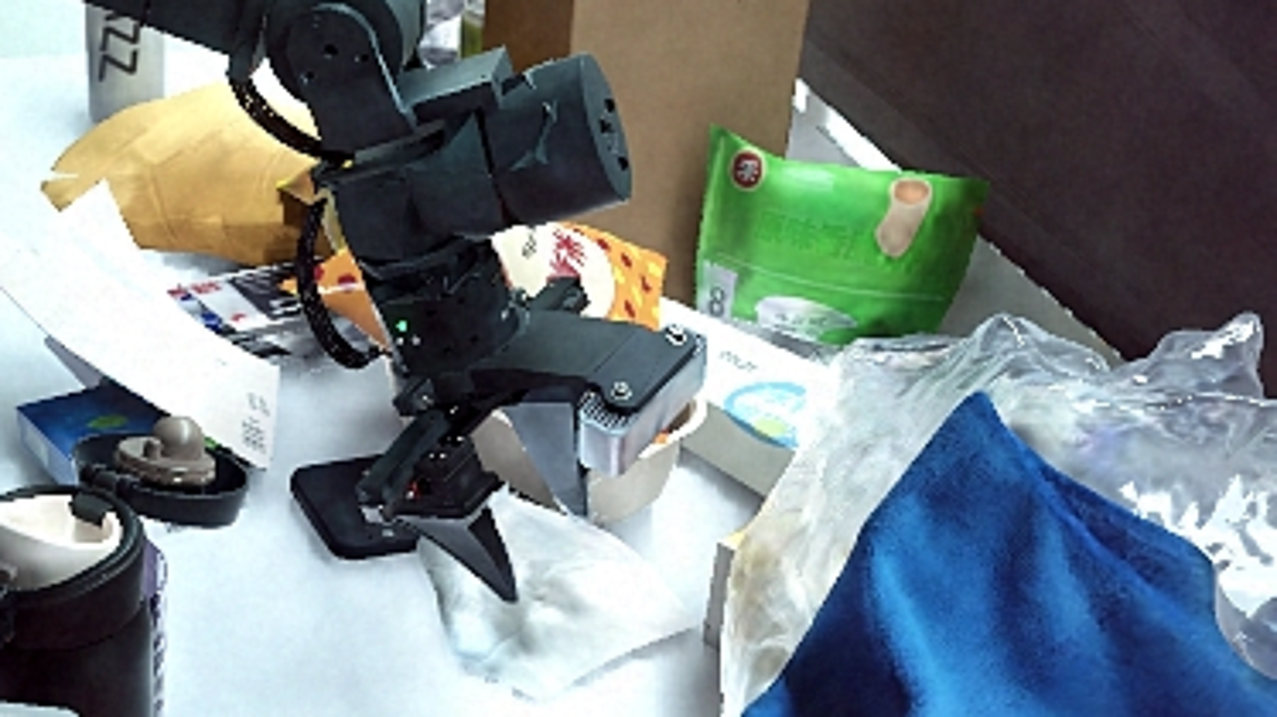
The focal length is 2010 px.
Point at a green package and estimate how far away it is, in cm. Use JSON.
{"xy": [790, 268], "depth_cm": 118.8}
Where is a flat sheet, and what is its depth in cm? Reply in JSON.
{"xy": [145, 332], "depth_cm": 109.6}
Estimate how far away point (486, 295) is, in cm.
83.1
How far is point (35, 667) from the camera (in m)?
0.638
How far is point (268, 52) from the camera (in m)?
0.790
